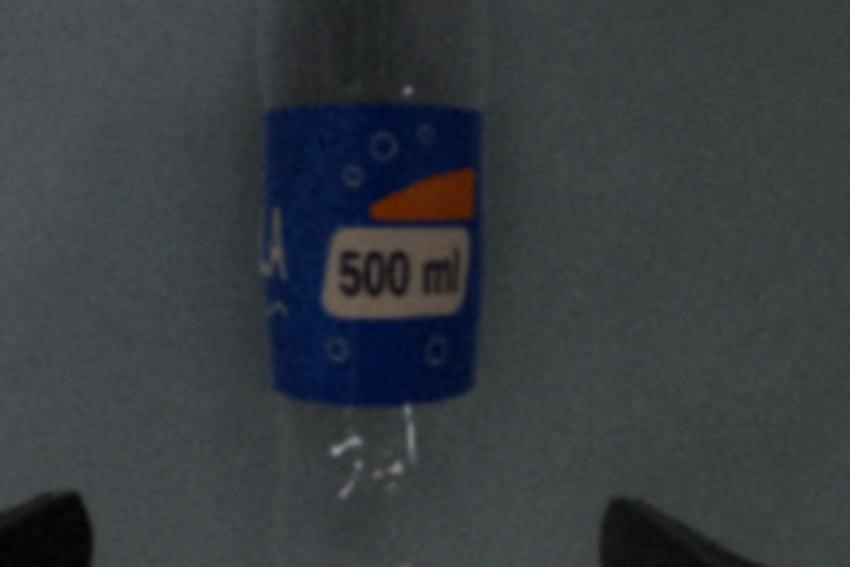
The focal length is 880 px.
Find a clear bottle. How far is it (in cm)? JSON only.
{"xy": [418, 43], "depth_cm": 19.6}
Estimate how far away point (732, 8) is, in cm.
27.7
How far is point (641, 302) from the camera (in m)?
0.286
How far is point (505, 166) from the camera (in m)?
0.269
